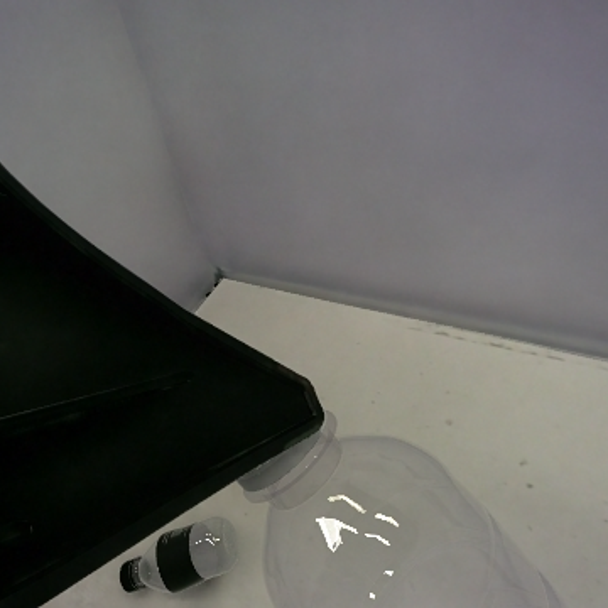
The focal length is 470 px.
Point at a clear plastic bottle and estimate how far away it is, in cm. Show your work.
Location: (188, 564)
Opposite edges: (130, 580), (236, 535)
Size in pixels = sqrt((236 - 130)^2 + (580 - 535)^2) = 115 px
True size ≈ 12.7 cm
Depth = focal length * true size / size in pixels = 470 * 12.7 / 115 = 51.9 cm
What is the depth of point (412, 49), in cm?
50.5
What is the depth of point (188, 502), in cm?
8.2
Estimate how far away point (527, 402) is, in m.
0.601
